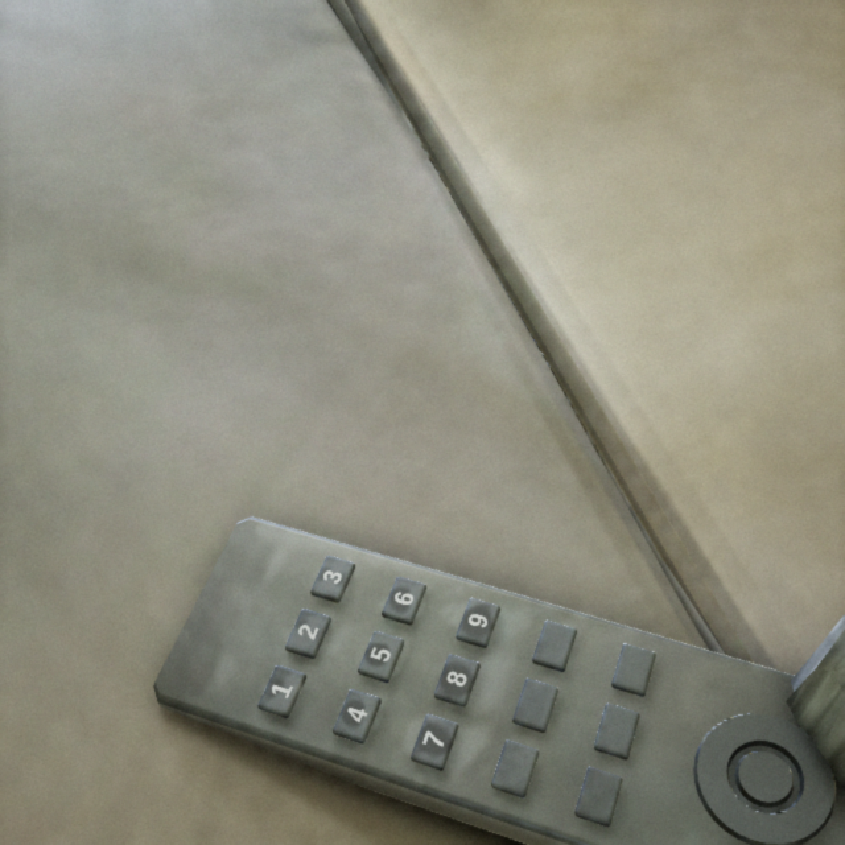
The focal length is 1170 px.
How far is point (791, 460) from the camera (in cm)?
26.2
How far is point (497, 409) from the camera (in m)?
0.27
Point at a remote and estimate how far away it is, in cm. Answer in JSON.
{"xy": [334, 683], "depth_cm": 22.1}
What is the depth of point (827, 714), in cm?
20.1
